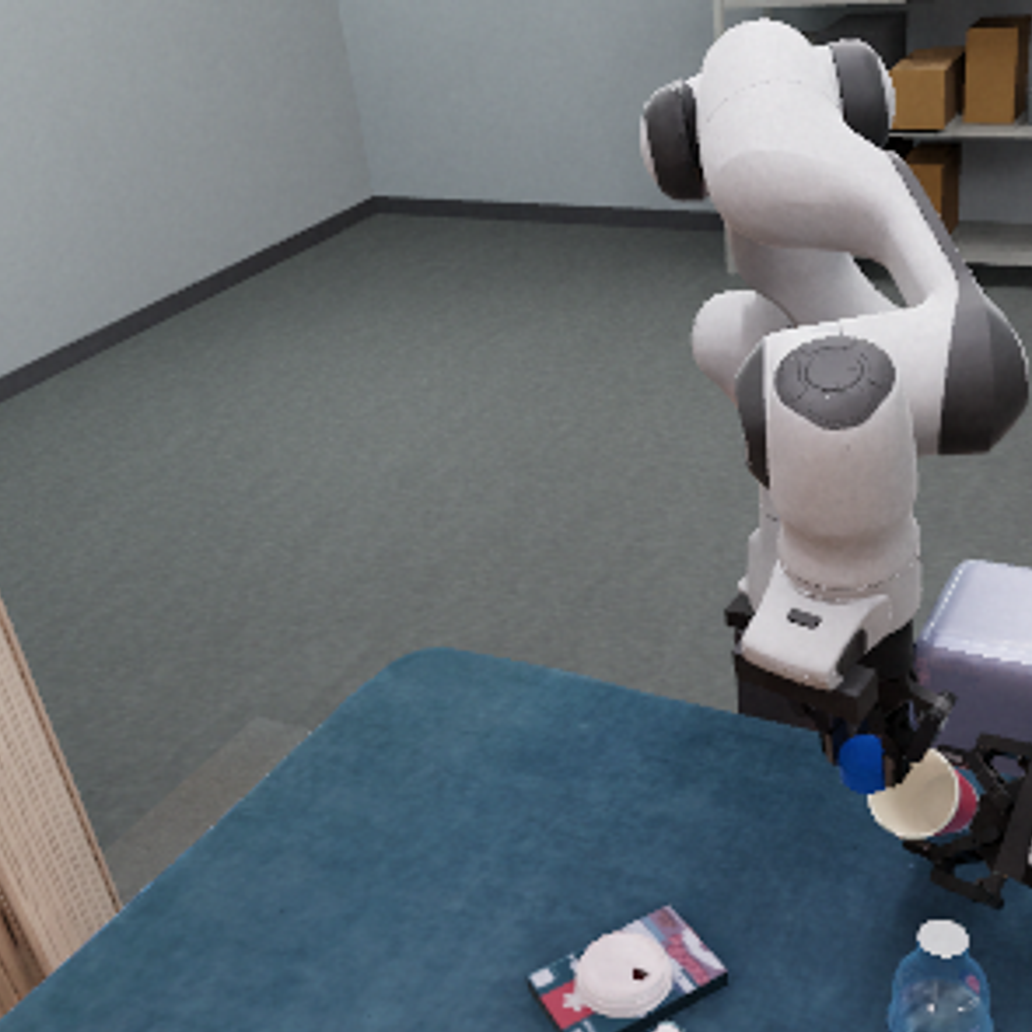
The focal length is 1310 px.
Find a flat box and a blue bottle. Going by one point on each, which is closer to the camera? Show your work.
Flat box: at (585, 1026), depth ≈ 107.8 cm
Blue bottle: at (956, 1023), depth ≈ 88.9 cm
Compare the depths: 88.9 < 107.8
Closer: blue bottle
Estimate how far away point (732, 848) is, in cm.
126.4
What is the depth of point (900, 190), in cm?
90.8
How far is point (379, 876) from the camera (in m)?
1.28
